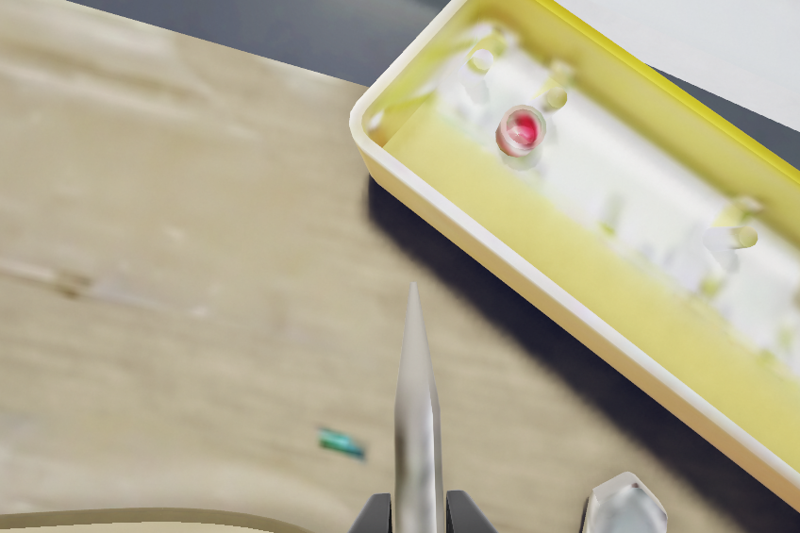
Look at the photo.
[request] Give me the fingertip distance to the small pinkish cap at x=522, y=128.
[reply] 3.9 inches
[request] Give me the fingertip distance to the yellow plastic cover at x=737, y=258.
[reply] 4.4 inches
